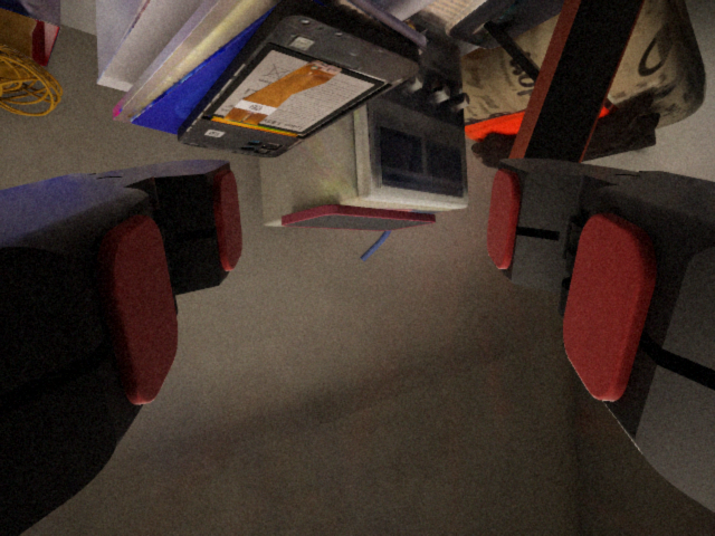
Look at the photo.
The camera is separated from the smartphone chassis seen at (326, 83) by 201 mm.
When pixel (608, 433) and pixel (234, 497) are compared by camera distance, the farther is pixel (608, 433).
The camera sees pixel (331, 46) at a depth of 169 mm.
